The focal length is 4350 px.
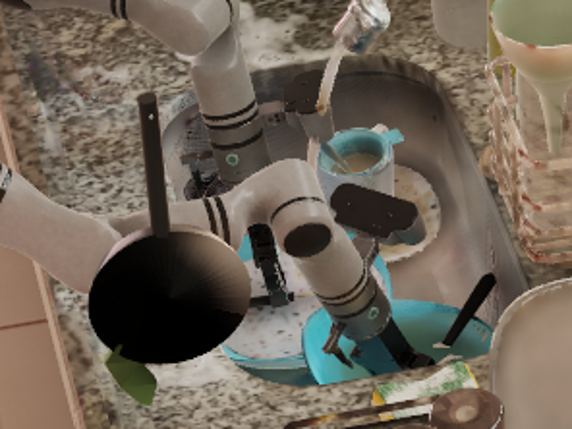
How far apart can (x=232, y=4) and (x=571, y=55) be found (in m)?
0.916

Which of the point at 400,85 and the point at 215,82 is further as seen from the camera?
the point at 400,85

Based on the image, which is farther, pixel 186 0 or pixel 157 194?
pixel 186 0

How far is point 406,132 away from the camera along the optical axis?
4691 mm

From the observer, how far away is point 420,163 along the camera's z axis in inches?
185.04

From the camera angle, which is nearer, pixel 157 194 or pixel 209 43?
pixel 157 194

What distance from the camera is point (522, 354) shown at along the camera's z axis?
13.239 ft

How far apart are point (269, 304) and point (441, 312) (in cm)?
18.5

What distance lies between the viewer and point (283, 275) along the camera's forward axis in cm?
450.3

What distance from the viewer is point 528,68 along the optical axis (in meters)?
3.494

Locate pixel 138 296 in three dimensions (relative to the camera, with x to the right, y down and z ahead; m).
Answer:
(-0.120, 0.067, 3.524)

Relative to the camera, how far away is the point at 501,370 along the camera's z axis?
4031 mm

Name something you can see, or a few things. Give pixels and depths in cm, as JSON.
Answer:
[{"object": "flexible chrome tap", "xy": [371, 12], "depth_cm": 429.0}]

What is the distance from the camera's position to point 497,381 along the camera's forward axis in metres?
4.031

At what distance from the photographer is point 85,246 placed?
3970 millimetres

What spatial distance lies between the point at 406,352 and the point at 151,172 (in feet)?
2.817

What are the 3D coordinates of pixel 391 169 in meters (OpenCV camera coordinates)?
(0.111, -0.048, 4.579)

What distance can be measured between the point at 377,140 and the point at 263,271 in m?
0.243
